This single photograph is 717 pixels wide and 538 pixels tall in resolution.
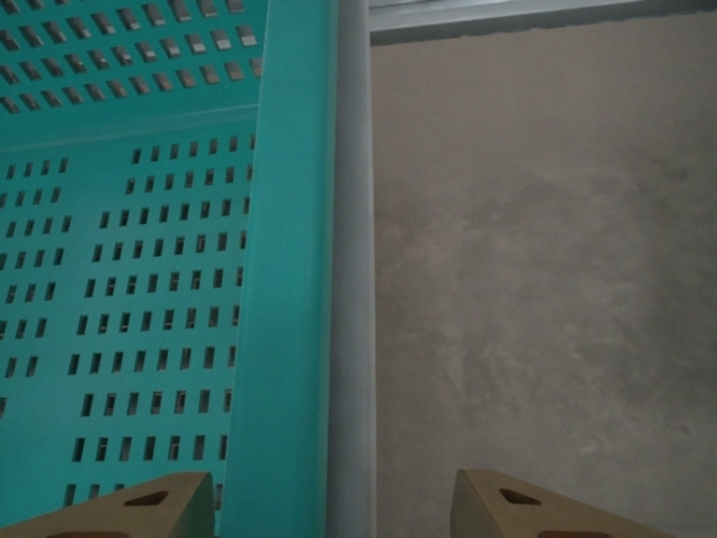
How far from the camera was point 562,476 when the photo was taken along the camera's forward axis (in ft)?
0.592

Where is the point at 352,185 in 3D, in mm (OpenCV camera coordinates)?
(-1, -17, 113)

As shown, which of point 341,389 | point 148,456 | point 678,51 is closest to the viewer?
point 341,389

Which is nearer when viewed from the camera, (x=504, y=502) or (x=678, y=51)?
(x=504, y=502)

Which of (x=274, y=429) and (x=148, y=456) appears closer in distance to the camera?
(x=274, y=429)

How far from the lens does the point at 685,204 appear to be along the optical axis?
0.208 m

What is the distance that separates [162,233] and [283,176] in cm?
14.6

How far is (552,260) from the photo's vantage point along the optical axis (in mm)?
210

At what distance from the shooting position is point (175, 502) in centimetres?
7.6

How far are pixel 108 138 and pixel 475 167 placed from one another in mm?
163

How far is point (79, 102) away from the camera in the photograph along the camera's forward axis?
244 millimetres

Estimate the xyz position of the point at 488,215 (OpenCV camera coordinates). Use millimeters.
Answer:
(53, -22, 222)

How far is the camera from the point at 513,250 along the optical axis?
214mm

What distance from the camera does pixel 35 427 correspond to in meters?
0.197

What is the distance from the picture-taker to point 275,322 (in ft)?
0.263

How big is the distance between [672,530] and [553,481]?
36 mm

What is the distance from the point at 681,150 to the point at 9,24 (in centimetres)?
26.6

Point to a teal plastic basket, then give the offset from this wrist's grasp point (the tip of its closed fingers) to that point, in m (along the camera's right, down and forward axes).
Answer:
(274,374), offset (-0.008, -0.024, -0.016)
